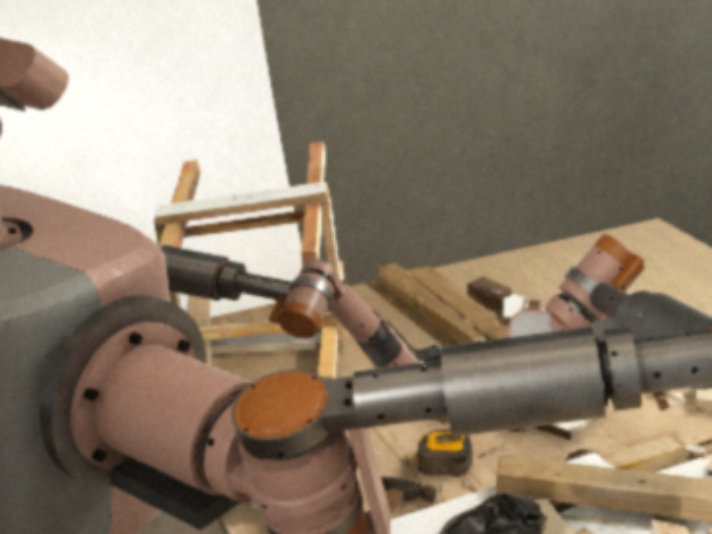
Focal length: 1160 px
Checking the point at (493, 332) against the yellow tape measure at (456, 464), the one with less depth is the yellow tape measure at (456, 464).
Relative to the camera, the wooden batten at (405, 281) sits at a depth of 2.261 meters.
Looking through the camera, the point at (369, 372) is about 0.853 meters away.
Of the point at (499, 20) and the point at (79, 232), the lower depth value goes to the point at (79, 232).
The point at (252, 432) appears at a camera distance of 0.847 meters.
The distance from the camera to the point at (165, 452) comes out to 0.931 meters.
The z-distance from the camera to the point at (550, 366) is 0.812 meters.
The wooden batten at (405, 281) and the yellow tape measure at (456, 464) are 0.617 meters apart.
